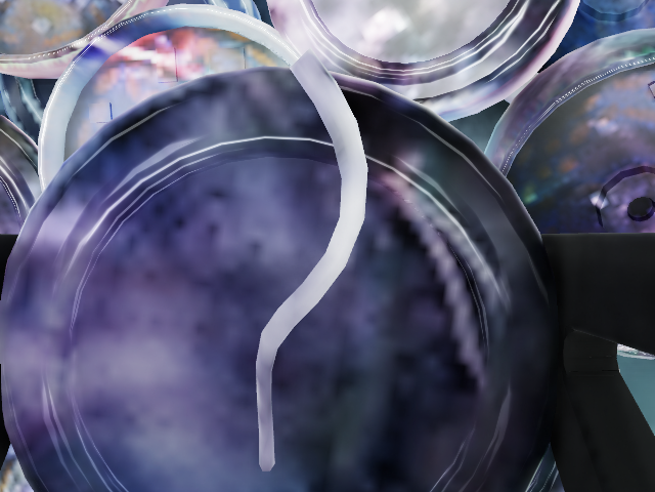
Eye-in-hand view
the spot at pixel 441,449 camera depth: 8.2 cm
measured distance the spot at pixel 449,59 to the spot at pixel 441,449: 8.2 cm
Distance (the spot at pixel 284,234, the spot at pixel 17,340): 3.1 cm
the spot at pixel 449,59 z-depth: 13.9 cm
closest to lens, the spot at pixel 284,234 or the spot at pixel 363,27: The spot at pixel 284,234
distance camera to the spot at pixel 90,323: 8.1 cm
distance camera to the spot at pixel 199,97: 7.9 cm
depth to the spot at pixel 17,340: 8.0 cm
